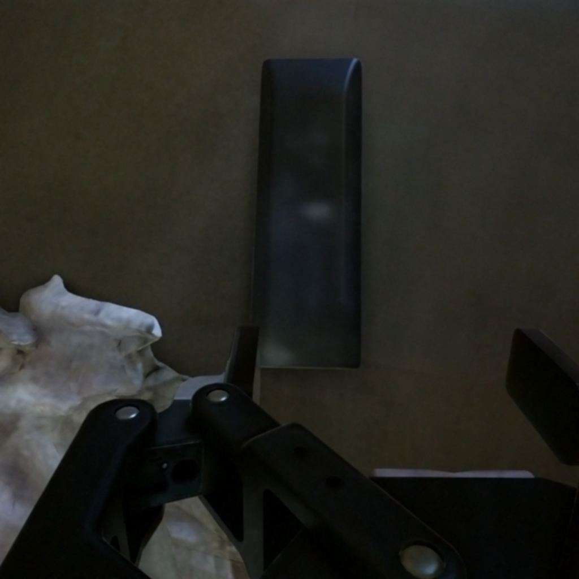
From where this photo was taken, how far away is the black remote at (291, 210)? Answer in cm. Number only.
24.6
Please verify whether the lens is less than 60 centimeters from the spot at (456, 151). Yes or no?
Yes
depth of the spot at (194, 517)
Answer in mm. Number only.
231
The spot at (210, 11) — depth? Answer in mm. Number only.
325
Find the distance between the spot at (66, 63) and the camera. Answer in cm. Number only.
32.3
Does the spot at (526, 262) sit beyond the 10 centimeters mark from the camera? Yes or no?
Yes
